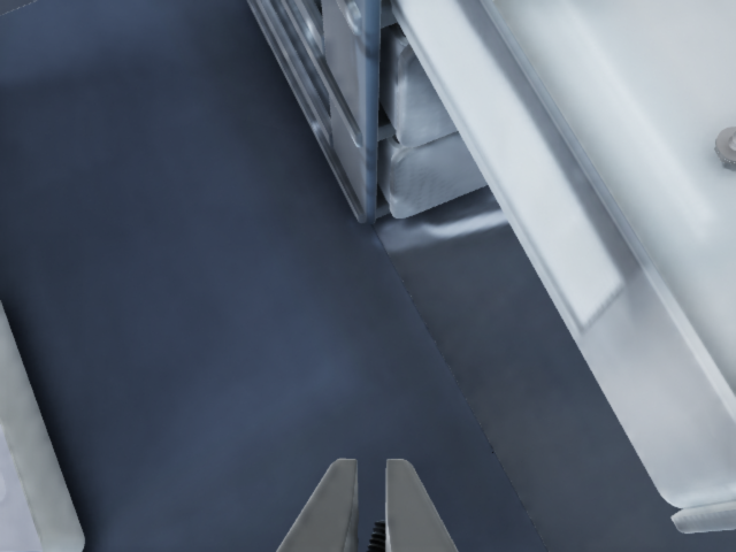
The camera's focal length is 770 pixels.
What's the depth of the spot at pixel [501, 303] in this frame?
Roughly 9.8 inches from the viewpoint.

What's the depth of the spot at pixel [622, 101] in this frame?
Roughly 6.1 inches from the viewpoint.

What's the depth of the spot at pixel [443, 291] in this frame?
Roughly 9.8 inches from the viewpoint.

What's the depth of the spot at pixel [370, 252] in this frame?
Roughly 9.9 inches from the viewpoint.

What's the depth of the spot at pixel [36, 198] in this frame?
Roughly 10.3 inches from the viewpoint.

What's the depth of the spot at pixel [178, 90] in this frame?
Roughly 10.8 inches from the viewpoint.

